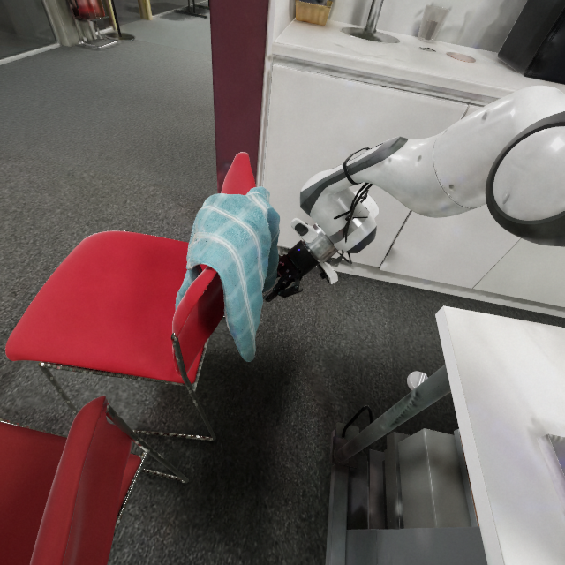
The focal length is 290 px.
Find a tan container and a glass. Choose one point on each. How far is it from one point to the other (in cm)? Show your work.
Tan container: at (306, 10), depth ≈ 105.4 cm
Glass: at (430, 28), depth ≈ 111.5 cm
Offset across the image ≈ 47.5 cm
Depth offset = 111.5 - 105.4 = 6.1 cm
Distance = √(offset across the image² + depth offset²) = √(47.5² + 6.1²) = 47.9 cm
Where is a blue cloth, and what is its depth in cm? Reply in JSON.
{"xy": [219, 229], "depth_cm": 47.4}
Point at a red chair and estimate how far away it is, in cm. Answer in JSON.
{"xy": [143, 335], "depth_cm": 70.8}
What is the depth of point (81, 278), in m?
0.771
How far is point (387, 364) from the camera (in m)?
1.226
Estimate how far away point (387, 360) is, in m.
1.237
